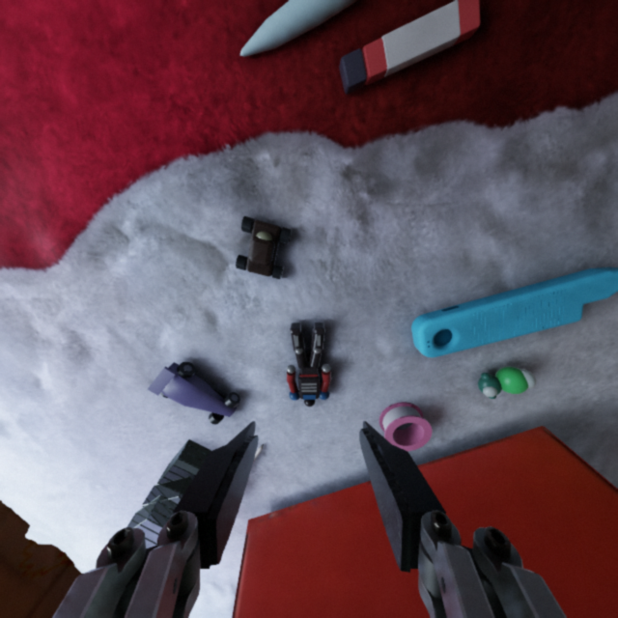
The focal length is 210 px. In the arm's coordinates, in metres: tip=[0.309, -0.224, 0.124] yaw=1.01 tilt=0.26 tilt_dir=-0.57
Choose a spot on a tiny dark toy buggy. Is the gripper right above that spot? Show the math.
Tiny dark toy buggy: pixel (264, 261)
Spot straight below the gripper: (309, 373)
Error right in the image ≈ -0.030 m
Error up in the image ≈ 0.092 m
Image right, in the arm's axes = (cos(yaw), sin(yaw)) = (cos(1.01), sin(1.01)) = (0.532, 0.847)
Image up, in the arm's axes = (-sin(yaw), cos(yaw)) = (-0.847, 0.532)
Move = error right * image right + error up * image up = -0.030 * (0.532, 0.847) + 0.092 * (-0.847, 0.532) = (-0.094, 0.024) m
Target = tip + move = (0.309, -0.224) + (-0.094, 0.024) = (0.215, -0.200) m
Distance to move = sqrt((-0.094)^2 + 0.024^2) = 0.097 m
Lined up (within 0.02 m)? 0.097 >= 0.02, so no
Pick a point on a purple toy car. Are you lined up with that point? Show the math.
Purple toy car: pixel (192, 394)
Spot straight below the gripper: (309, 373)
Error right in the image ≈ -0.097 m
Error up in the image ≈ -0.016 m
Image right, in the arm's axes = (cos(yaw), sin(yaw)) = (cos(1.01), sin(1.01)) = (0.532, 0.847)
Image up, in the arm's axes = (-sin(yaw), cos(yaw)) = (-0.847, 0.532)
Move = error right * image right + error up * image up = -0.097 * (0.532, 0.847) + (-0.016) * (-0.847, 0.532) = (-0.038, -0.091) m
Target = tip + move = (0.309, -0.224) + (-0.038, -0.091) = (0.271, -0.315) m
Distance to move = sqrt((-0.038)^2 + (-0.091)^2) = 0.099 m
Lined up (within 0.02 m)? 0.099 >= 0.02, so no
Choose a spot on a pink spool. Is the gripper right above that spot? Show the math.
Pink spool: pixel (404, 411)
Spot straight below the gripper: (309, 373)
Error right in the image ≈ 0.086 m
Error up in the image ≈ -0.044 m
Image right, in the arm's axes = (cos(yaw), sin(yaw)) = (cos(1.01), sin(1.01)) = (0.532, 0.847)
Image up, in the arm's axes = (-sin(yaw), cos(yaw)) = (-0.847, 0.532)
Move = error right * image right + error up * image up = 0.086 * (0.532, 0.847) + (-0.044) * (-0.847, 0.532) = (0.083, 0.049) m
Target = tip + move = (0.309, -0.224) + (0.083, 0.049) = (0.392, -0.175) m
Distance to move = sqrt(0.083^2 + 0.049^2) = 0.096 m
Lined up (within 0.02 m)? 0.096 >= 0.02, so no
